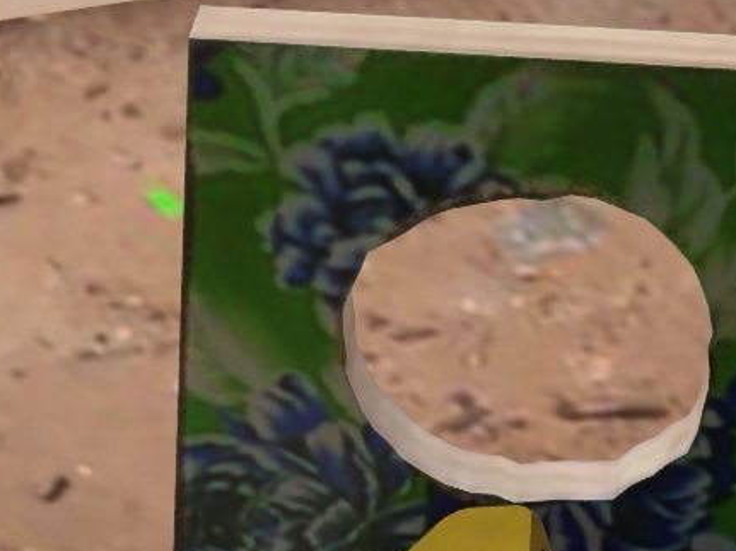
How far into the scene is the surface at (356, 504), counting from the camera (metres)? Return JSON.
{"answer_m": 0.606}
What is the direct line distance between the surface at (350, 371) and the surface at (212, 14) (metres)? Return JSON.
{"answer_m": 0.066}
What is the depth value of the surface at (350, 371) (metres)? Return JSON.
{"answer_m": 0.596}
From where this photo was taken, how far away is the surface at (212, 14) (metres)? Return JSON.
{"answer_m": 0.573}
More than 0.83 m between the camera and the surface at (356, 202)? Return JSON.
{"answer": false}
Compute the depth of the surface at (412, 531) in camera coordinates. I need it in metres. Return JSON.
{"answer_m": 0.607}
